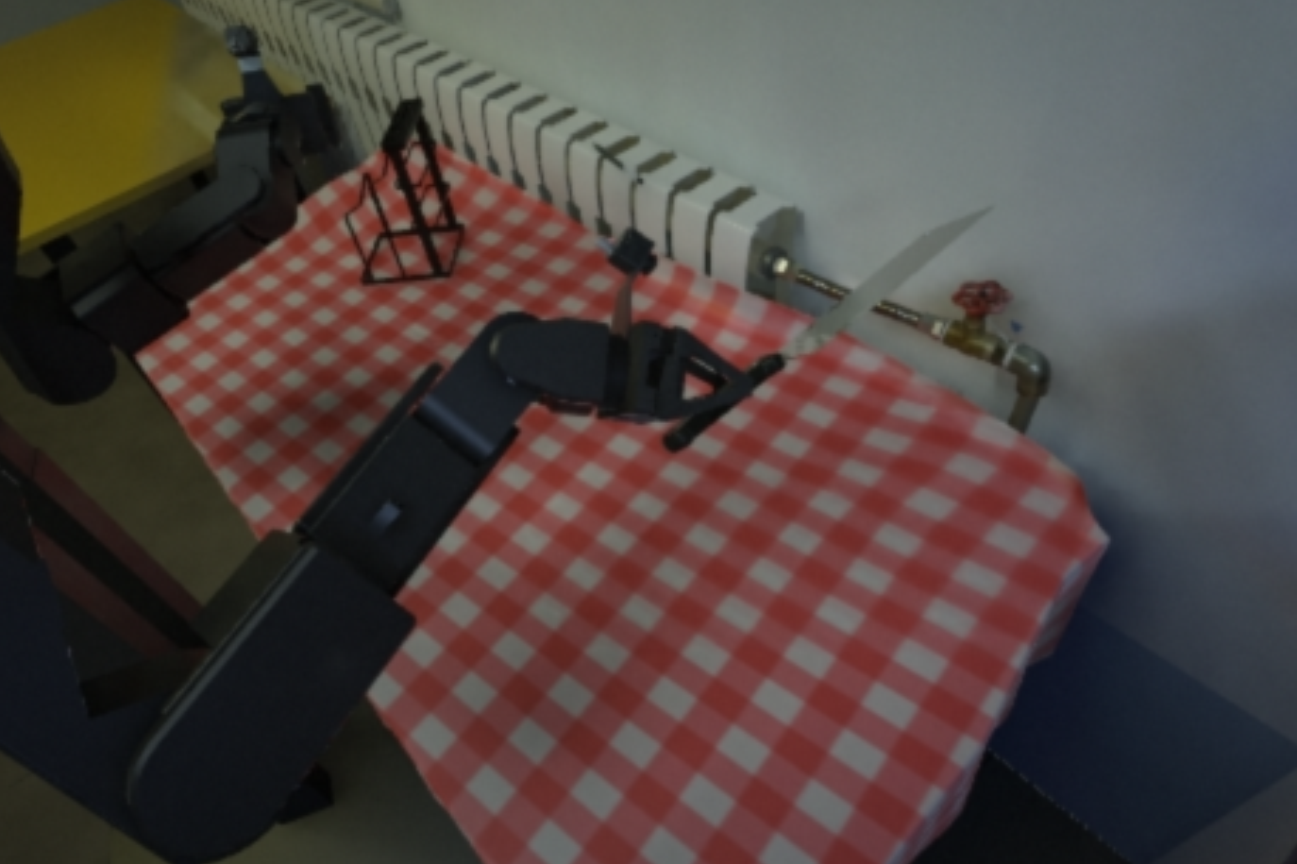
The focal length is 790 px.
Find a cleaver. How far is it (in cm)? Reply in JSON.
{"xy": [862, 304], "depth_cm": 59.1}
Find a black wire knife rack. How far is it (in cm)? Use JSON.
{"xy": [397, 143], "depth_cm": 98.5}
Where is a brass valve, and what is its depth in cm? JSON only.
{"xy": [1026, 403], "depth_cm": 80.1}
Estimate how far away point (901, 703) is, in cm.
66.2
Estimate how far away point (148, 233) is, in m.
0.797
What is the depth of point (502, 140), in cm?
122.1
